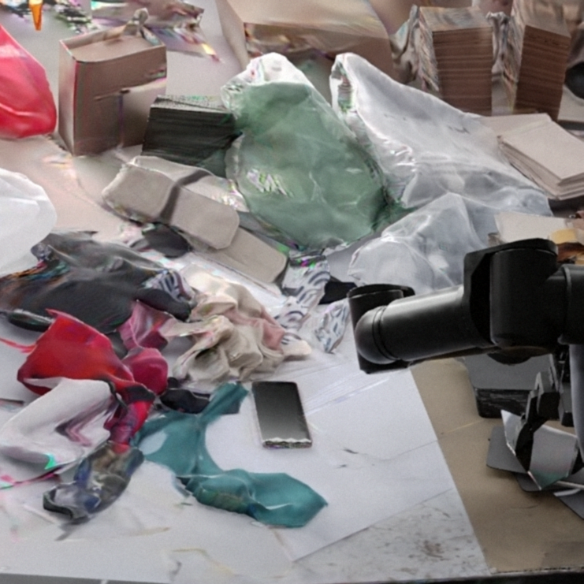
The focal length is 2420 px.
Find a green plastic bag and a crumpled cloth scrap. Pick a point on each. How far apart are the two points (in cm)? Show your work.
Green plastic bag: at (300, 187), depth ≈ 420.0 cm
Crumpled cloth scrap: at (106, 489), depth ≈ 363.4 cm
Gap across the image ≈ 57.8 cm
Depth gap = 420.0 − 363.4 = 56.6 cm
Total distance = √(gap across the image² + depth gap²) = √(57.8² + 56.6²) = 80.9 cm
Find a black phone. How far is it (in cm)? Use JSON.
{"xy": [273, 411], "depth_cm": 382.2}
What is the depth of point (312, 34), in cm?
455.4
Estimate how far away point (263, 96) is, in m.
4.27
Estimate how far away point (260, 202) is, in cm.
419.2
